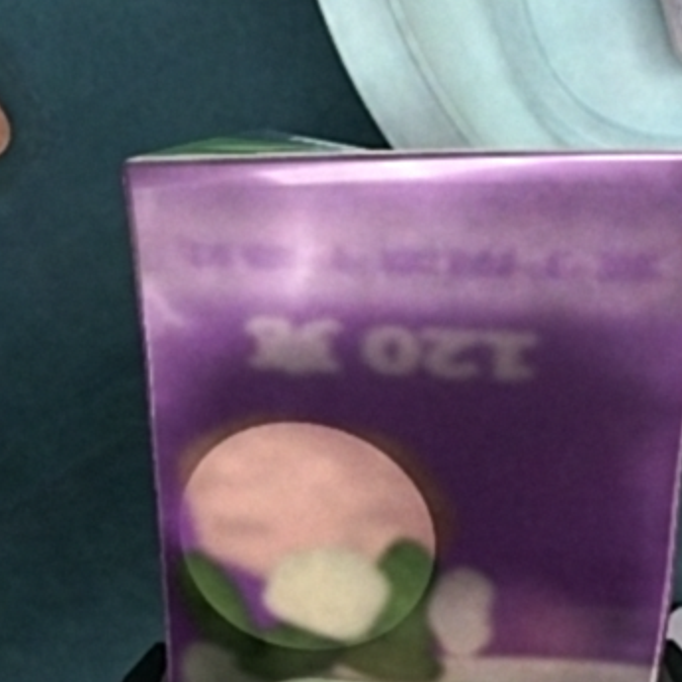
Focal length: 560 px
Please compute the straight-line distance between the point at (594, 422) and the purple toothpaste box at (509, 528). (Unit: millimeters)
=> 15 mm.
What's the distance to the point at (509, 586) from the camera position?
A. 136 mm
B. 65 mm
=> B.
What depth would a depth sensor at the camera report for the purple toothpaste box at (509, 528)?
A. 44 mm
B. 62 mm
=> B.
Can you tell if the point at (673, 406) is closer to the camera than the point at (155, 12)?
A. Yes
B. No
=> A.
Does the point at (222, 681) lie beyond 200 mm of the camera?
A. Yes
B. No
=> B.
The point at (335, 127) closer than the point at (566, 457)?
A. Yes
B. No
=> B.
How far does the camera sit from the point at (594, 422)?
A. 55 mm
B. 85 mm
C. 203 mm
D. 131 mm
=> A.
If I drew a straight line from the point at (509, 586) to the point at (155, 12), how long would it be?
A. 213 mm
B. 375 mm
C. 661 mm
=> A.
